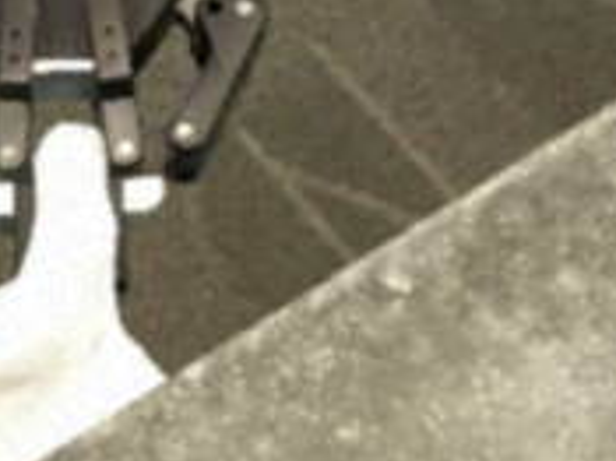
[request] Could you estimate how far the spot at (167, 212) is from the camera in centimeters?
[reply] 142.2
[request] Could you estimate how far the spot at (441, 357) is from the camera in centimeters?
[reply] 41.2
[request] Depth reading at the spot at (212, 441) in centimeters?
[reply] 39.6
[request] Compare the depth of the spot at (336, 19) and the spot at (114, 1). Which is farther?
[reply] spot at (336, 19)
